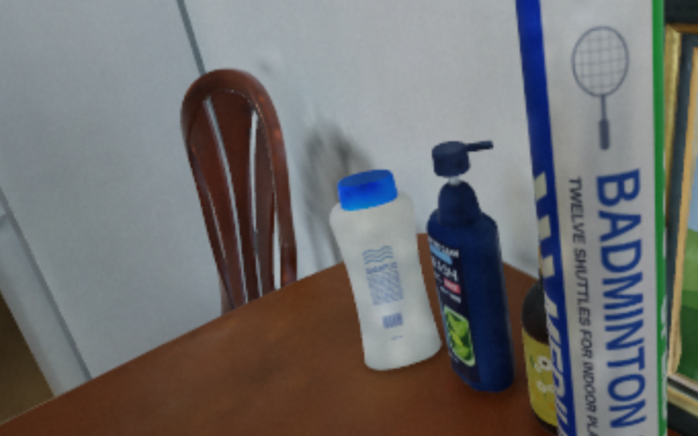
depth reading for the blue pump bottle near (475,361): 59.0 cm
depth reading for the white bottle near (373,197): 59.7 cm
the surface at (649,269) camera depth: 31.0 cm
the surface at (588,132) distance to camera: 27.7 cm
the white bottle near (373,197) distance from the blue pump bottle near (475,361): 18.1 cm
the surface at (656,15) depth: 25.8 cm
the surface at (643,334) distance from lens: 32.5 cm
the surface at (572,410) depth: 36.7 cm
